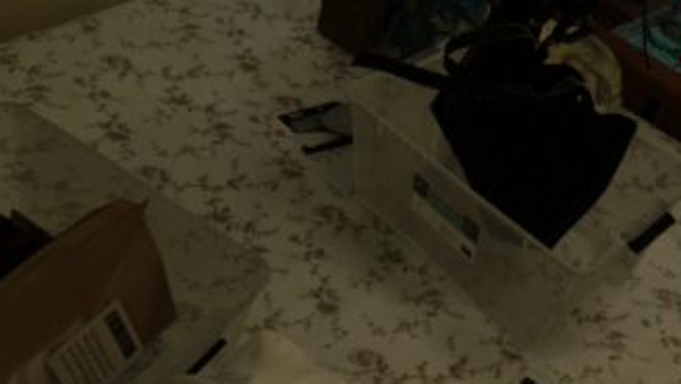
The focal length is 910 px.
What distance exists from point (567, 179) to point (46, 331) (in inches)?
32.11

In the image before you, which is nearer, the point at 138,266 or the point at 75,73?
the point at 138,266

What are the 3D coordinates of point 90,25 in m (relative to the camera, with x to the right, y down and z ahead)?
(-0.572, -0.382, 2.079)

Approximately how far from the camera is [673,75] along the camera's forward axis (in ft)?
6.618

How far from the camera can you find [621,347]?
1586 mm

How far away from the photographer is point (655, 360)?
1.570m

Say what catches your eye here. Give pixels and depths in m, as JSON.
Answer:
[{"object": "black bag", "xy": [499, 135], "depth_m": 1.518}, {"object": "brown cardboard package", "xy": [111, 293], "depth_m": 1.314}]

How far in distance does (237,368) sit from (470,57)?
714 mm

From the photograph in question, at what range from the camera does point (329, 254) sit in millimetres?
1669

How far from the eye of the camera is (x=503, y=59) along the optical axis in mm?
1467

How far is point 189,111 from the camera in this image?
6.241ft

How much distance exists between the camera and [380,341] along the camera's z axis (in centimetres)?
154.5

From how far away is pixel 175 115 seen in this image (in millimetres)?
1891

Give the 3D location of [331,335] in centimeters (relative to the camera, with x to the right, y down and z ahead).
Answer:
(-1.4, 23.6, 154.2)

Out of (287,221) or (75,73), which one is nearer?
(287,221)

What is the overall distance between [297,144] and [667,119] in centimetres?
86.5

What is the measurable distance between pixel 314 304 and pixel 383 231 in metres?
0.229

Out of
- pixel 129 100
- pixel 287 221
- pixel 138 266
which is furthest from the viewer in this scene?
pixel 129 100
